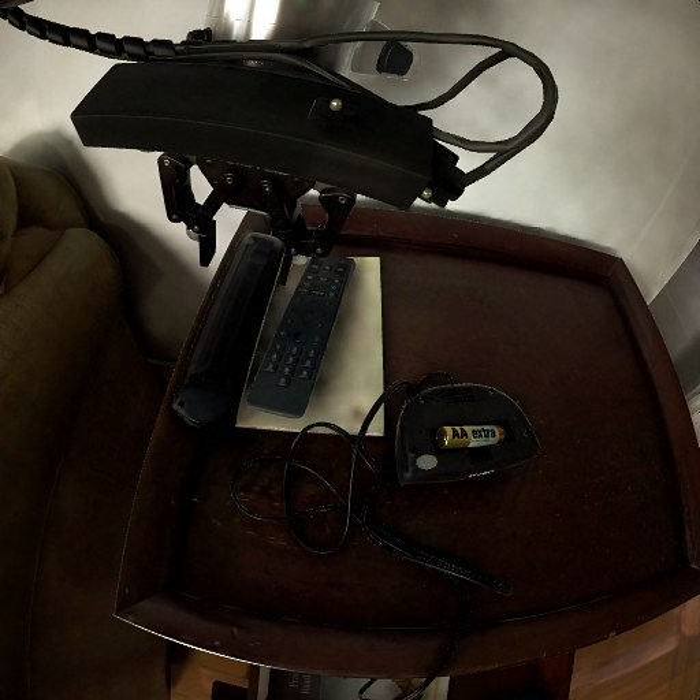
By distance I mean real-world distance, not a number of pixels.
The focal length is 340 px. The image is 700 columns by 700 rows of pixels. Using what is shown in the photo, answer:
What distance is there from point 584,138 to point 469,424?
354 mm

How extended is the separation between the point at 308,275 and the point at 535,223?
313mm

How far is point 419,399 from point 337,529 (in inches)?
4.17

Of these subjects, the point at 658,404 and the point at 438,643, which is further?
the point at 658,404

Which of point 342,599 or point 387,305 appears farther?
point 387,305

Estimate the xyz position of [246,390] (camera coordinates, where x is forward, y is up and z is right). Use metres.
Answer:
(0.261, -0.032, -0.082)

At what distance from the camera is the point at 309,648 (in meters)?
0.15

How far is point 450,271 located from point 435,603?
31.5 cm

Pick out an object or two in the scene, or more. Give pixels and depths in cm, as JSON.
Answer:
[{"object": "battery", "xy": [446, 439], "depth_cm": 19.7}, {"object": "black remote control", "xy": [271, 386], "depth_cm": 23.4}]

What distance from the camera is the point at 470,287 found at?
342mm

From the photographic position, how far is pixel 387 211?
0.37m

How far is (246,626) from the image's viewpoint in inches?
6.06

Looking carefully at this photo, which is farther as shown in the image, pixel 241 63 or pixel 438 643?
pixel 438 643

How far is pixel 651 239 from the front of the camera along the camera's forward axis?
13.88 inches

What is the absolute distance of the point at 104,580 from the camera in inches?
15.15

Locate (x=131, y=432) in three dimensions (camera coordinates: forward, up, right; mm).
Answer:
(534, -155, -408)

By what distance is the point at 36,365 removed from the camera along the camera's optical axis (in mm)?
270

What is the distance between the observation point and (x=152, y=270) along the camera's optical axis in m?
0.53
